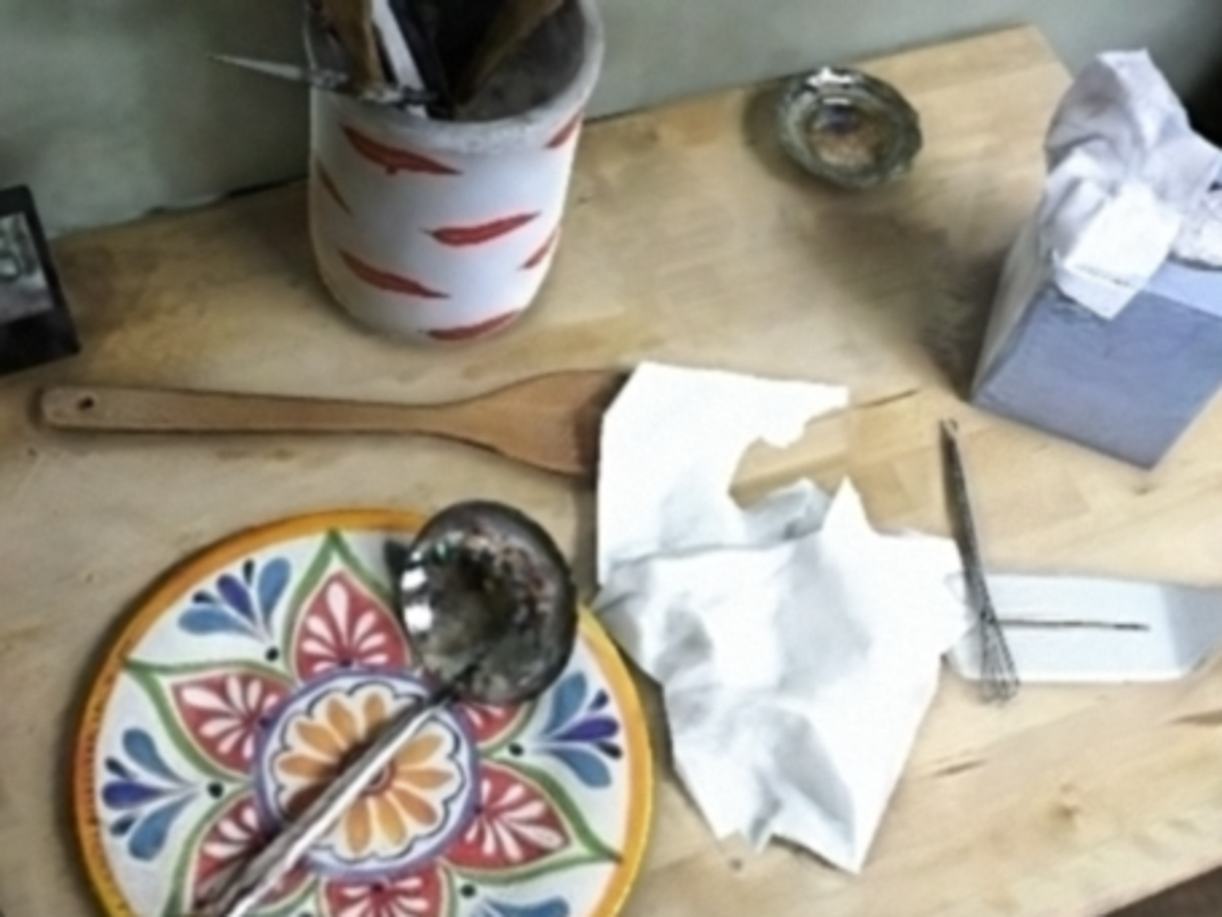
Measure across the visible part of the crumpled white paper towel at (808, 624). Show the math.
True size ≈ 18.8 cm
Opposite edges: (597, 597), (955, 643)
Apparent size = √((955 - 597)² + (643 - 597)²) = 361 px
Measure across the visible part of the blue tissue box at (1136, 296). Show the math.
True size ≈ 18.2 cm
Opposite edges: (1087, 447), (1191, 129)
Apparent size = √((1191 - 1087)² + (447 - 129)²) = 335 px
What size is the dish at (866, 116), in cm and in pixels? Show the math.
True size ≈ 9.0 cm
Opposite edges: (781, 93), (914, 160)
Apparent size = √((914 - 781)² + (160 - 93)²) = 149 px
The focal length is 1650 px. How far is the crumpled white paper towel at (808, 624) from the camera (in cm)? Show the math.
Depth = focal length · true size / apparent size = 1650 · 18.8 / 361 = 85.9 cm
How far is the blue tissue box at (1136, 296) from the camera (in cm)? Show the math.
Depth = focal length · true size / apparent size = 1650 · 18.2 / 335 = 89.6 cm
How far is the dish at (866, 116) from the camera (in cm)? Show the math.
Depth = focal length · true size / apparent size = 1650 · 9.0 / 149 = 99.7 cm
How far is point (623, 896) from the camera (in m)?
0.757
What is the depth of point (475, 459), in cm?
87.6
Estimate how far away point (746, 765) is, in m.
0.802
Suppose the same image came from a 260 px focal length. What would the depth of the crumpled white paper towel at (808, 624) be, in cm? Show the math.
Depth = focal length · true size / apparent size = 260 · 18.8 / 361 = 13.5 cm
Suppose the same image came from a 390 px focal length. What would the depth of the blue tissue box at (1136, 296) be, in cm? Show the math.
Depth = focal length · true size / apparent size = 390 · 18.2 / 335 = 21.2 cm
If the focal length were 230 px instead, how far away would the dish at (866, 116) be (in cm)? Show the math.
Depth = focal length · true size / apparent size = 230 · 9.0 / 149 = 13.9 cm
